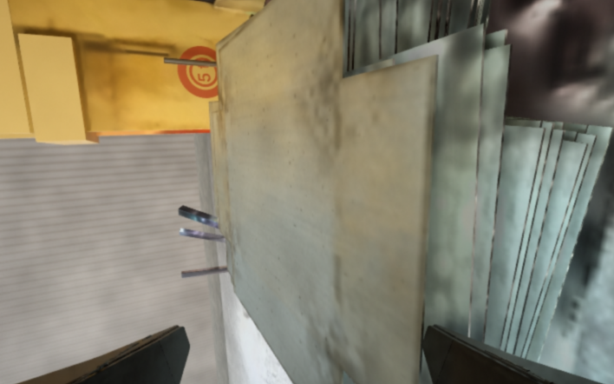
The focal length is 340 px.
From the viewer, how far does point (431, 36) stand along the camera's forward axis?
0.12 metres

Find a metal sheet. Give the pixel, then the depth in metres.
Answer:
[295, 169], 0.169 metres

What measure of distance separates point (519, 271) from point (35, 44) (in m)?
1.33

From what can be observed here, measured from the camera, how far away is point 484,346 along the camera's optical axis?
0.09 m

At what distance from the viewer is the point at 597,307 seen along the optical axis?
4.09 inches

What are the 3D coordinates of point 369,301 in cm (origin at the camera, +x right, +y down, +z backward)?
(2.2, 3.9, -12.2)

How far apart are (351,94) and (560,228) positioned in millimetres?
75

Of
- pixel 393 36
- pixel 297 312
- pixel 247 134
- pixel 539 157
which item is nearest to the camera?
pixel 539 157

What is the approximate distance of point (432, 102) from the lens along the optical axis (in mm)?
89

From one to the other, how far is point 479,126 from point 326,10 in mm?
73

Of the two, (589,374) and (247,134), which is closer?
(589,374)

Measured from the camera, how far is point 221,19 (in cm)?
128.6

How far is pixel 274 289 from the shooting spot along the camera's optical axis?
214mm

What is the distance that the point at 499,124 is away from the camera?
3.57 inches

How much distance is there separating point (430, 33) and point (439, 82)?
2.5 centimetres

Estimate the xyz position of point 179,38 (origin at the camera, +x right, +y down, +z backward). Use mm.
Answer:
(-452, -544, -1230)

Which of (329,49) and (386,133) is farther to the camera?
(329,49)

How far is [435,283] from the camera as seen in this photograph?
11.4 cm
